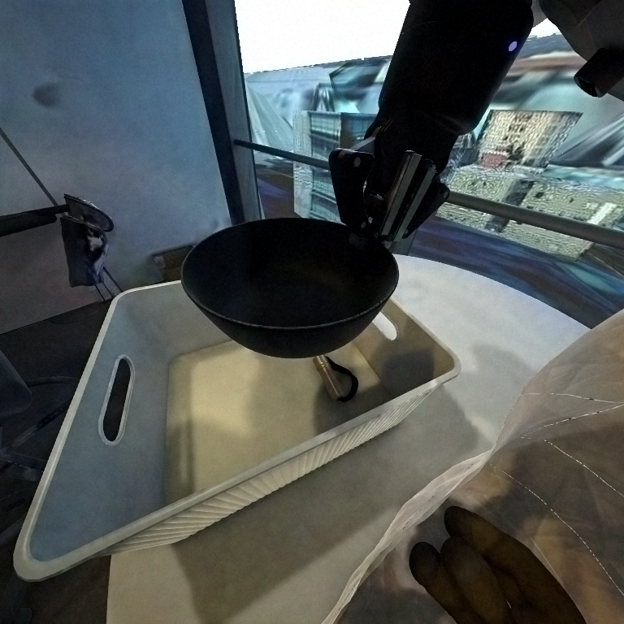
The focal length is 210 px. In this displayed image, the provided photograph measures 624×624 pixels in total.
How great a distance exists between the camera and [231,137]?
5.143 ft

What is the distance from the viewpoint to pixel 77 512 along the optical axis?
0.160m

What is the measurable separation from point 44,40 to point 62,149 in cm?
41.2

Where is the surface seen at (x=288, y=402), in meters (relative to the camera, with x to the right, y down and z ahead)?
(-0.041, 0.156, 0.359)

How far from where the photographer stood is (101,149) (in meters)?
1.194

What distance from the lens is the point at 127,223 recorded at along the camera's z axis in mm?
1439

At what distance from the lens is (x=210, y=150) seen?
59.87 inches

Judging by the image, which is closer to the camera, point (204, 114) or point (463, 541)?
point (463, 541)

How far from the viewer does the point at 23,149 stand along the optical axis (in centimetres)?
103.6

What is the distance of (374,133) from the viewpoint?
0.152 meters

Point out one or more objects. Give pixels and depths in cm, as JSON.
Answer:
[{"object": "brown soft toy", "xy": [482, 548], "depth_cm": 21.6}, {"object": "small torch", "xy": [335, 391], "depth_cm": 35.1}, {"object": "storage box", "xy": [235, 413], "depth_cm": 34.4}, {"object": "black pan", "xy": [255, 275], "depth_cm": 24.8}]

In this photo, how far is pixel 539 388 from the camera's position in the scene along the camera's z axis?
0.134m

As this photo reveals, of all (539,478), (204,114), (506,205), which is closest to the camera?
(539,478)

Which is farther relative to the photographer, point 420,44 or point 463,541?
point 463,541

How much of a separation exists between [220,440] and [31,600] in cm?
104.6

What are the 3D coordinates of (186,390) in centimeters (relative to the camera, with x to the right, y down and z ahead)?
(-22.2, 13.9, 36.8)

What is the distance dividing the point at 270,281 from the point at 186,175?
179.7 cm

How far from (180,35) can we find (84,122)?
717 mm
